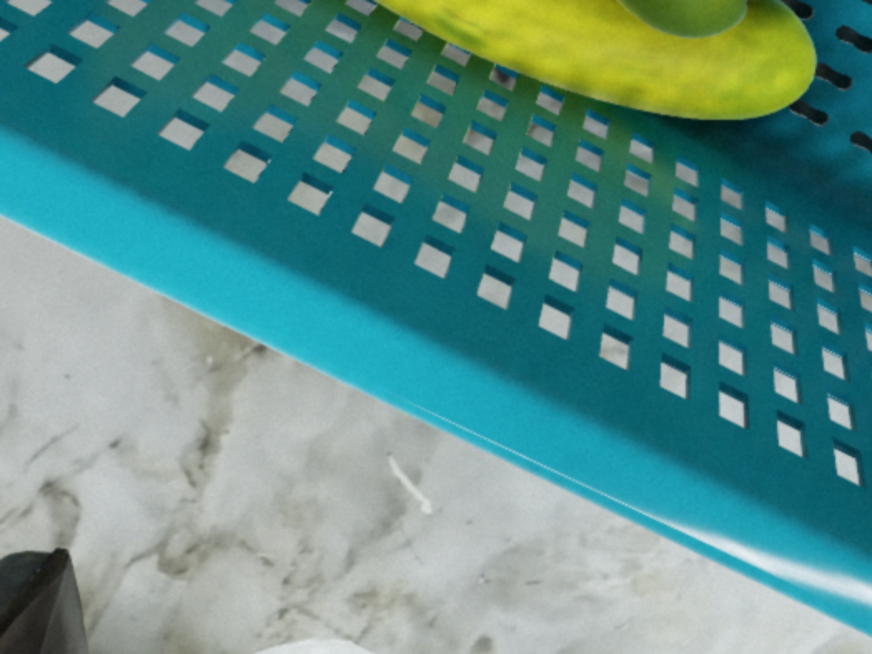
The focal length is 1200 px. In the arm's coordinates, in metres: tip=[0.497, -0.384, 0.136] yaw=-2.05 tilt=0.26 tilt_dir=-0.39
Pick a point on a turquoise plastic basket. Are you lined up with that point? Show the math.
Turquoise plastic basket: at (142, 208)
Spot straight below the gripper: (551, 188)
Gap right in the picture ≈ -0.055 m
Gap up in the picture ≈ 0.013 m
Picture right, in the arm's axes = (cos(yaw), sin(yaw)) = (cos(-2.05), sin(-2.05)) = (-0.461, -0.887)
Picture up, in the arm's axes = (-sin(yaw), cos(yaw)) = (0.887, -0.461)
Move = gap right × picture right + gap up × picture up = -0.055 × (-0.461, -0.887) + 0.013 × (0.887, -0.461) = (0.037, 0.043) m
New position = tip + move = (0.497, -0.384) + (0.037, 0.043) = (0.534, -0.341) m
Length of the move = √(0.037² + 0.043²) = 0.057 m
Lined up (within 0.02 m)? 0.057 ≥ 0.02, so no
